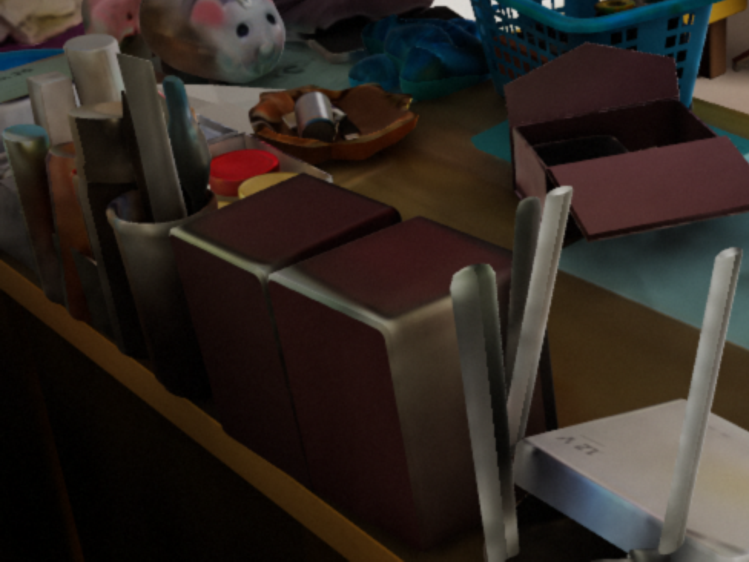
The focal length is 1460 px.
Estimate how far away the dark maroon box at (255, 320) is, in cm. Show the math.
Actual size ≈ 16.6 cm
Endpoints: (222, 426), (303, 172)
Size in pixels = √((303 - 222)² + (426 - 172)²) = 267 px
Distance = focal length · actual size / size in pixels = 1460 · 16.6 / 267 = 90.8 cm
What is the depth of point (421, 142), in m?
1.314
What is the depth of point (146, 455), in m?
1.128
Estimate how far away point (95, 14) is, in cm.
150.7
